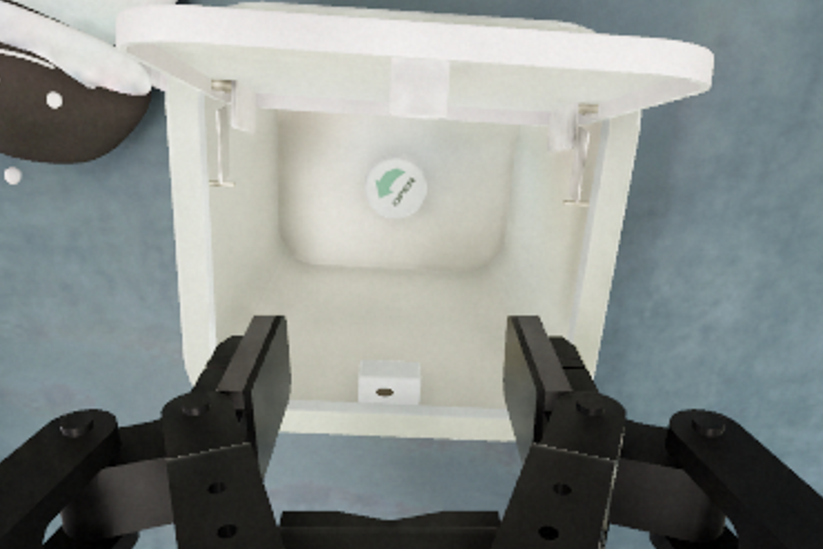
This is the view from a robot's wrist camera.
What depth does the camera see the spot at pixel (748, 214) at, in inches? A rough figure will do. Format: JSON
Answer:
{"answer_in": 15}
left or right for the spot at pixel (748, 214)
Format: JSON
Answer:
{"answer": "right"}
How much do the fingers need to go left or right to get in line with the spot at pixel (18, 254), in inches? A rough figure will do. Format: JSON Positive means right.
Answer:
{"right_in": -8}
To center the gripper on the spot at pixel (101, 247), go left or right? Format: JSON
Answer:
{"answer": "left"}
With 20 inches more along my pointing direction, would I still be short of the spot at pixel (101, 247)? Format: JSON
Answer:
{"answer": false}
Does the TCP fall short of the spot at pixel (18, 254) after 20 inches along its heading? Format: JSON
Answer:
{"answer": false}
